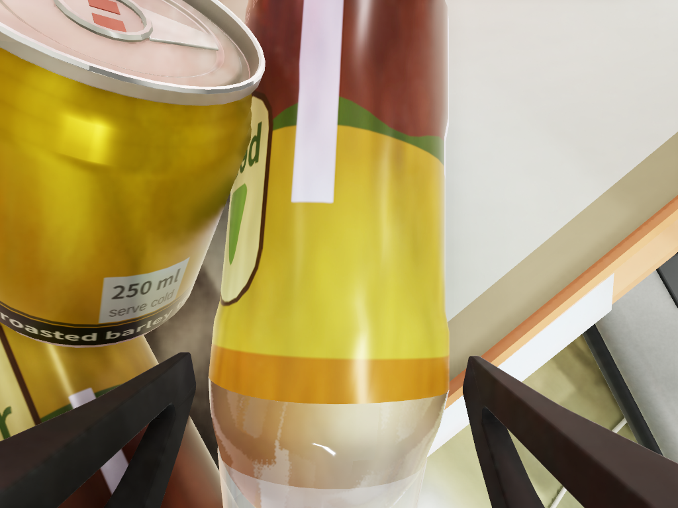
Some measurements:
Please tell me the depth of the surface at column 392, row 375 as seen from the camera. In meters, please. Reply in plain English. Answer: Looking through the camera, the surface at column 392, row 375 is about 0.089 m away.
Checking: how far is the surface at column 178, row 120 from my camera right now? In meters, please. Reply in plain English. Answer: The surface at column 178, row 120 has a depth from the camera of 0.073 m.
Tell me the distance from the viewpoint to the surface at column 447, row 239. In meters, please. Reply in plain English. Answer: Measured from the camera, the surface at column 447, row 239 is 0.152 m away.
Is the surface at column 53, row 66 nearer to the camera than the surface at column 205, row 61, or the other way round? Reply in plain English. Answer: In this photo, of the surface at column 205, row 61 and the surface at column 53, row 66, the one closer to the camera is the surface at column 53, row 66.
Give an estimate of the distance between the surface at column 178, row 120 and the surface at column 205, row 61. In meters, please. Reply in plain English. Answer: The vector from the surface at column 178, row 120 to the surface at column 205, row 61 has a length of 0.021 m.
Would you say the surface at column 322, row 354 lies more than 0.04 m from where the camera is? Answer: yes
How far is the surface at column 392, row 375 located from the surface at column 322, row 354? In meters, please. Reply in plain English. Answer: The distance of the surface at column 392, row 375 from the surface at column 322, row 354 is about 0.018 m.
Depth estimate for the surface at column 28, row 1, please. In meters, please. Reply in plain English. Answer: The surface at column 28, row 1 sits 0.068 m from the camera.
